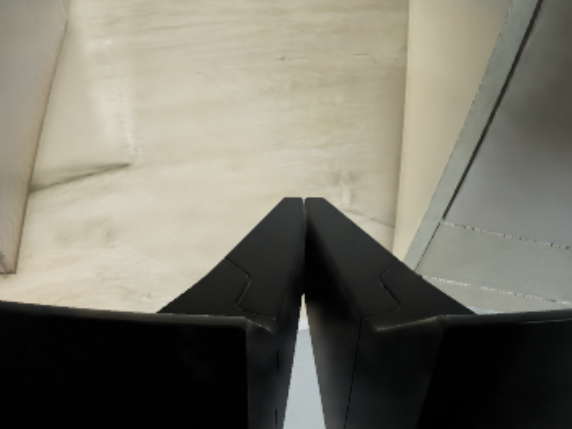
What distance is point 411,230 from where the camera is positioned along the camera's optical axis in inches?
18.47

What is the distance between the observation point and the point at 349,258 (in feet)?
0.263

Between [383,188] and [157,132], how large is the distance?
0.910 ft

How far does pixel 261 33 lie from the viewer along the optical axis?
2.517ft

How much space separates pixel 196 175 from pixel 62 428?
560mm

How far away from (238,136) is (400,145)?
19.9cm

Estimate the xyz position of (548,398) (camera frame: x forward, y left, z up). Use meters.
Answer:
(0.043, -0.024, -0.017)

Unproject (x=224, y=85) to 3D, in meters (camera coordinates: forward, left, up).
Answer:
(0.690, 0.082, 0.170)

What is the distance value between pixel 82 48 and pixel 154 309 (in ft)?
1.440

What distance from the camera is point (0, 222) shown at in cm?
46.4

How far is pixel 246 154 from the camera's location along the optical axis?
0.621m

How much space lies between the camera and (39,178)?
574mm

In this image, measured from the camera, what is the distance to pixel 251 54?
734 millimetres

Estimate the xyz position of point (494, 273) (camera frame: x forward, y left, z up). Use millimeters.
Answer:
(468, -192, -56)

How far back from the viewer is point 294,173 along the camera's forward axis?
1.996 feet

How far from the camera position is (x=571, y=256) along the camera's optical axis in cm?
42.6
